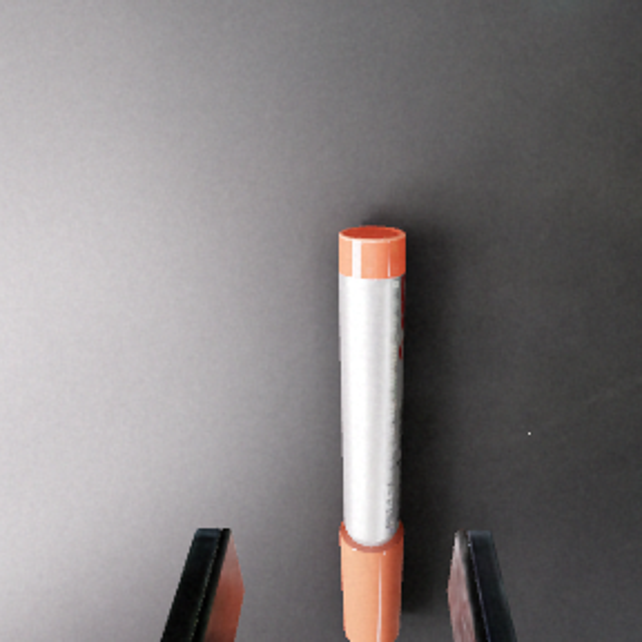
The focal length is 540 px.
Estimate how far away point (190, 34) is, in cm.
12.3
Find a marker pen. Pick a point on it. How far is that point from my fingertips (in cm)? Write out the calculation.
Where the fingertips would meet: pixel (347, 548), depth ≈ 11.1 cm
Marker pen: pixel (368, 333), depth ≈ 13.2 cm
Ahead = object depth - fingertip depth = 13.2 - 11.1 = 2.1 cm
Right of the fingertips ≈ 0.4 cm
Down from the fingertips ≈ -4.4 cm
Total distance = √(ahead² + right² + down²) = √(2.1² + 0.4² + (-4.4)²) = 4.9 cm
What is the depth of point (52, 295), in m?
0.15
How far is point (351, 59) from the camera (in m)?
0.12
